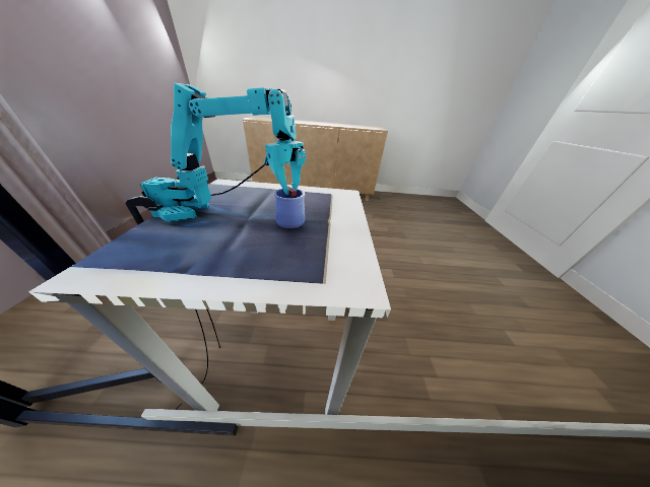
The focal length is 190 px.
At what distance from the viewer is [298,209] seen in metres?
0.418

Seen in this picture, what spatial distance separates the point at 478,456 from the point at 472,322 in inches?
24.37

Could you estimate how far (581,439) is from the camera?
736 mm

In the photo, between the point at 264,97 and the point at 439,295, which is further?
the point at 439,295

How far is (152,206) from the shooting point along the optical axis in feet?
1.370

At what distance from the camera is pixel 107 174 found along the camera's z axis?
55.01 inches

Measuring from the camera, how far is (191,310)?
1061 millimetres

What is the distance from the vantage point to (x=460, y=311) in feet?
3.850

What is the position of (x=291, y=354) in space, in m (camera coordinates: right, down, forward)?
(-0.158, 0.533, 0.914)

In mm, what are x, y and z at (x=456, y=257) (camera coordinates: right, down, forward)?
(1115, 116, 1617)

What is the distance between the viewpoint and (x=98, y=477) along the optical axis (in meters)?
0.592

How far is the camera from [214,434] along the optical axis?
0.683m

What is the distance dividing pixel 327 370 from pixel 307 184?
6.392 feet

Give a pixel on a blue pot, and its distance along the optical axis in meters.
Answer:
(295, 207), 0.411 meters

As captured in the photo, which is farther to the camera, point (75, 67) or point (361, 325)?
point (75, 67)

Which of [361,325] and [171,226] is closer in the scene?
[361,325]

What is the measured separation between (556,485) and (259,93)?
1410 mm

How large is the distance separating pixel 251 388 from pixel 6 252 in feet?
4.767
